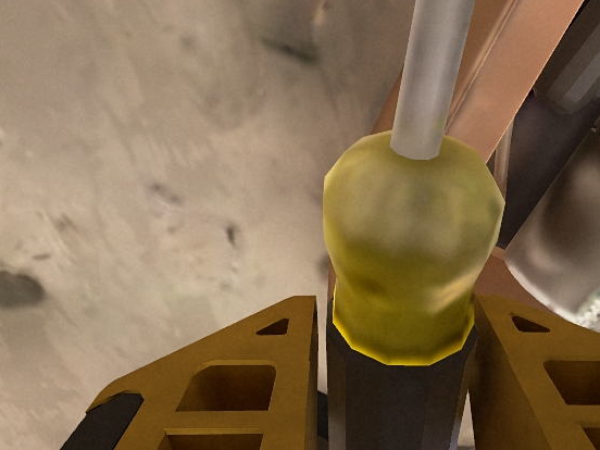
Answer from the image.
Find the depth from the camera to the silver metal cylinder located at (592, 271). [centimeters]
Approx. 18.2 cm.

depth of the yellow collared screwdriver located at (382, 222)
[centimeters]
Approx. 5.7 cm.

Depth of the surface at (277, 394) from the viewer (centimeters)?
Approx. 6.3 cm.

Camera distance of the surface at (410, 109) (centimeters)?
Approx. 5.6 cm.

